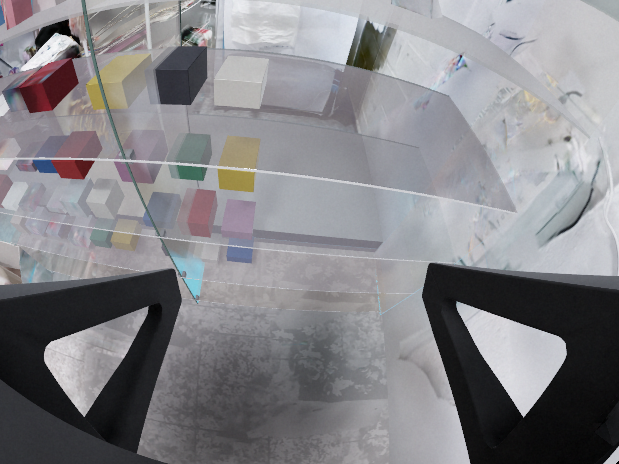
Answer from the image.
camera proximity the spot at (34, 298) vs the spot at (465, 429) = spot at (34, 298)
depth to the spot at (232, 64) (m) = 0.462
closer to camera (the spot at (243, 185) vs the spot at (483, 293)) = spot at (483, 293)
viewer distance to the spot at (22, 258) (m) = 0.666
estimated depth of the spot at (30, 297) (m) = 0.029
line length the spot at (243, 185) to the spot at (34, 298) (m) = 0.660
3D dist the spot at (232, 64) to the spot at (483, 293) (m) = 0.573
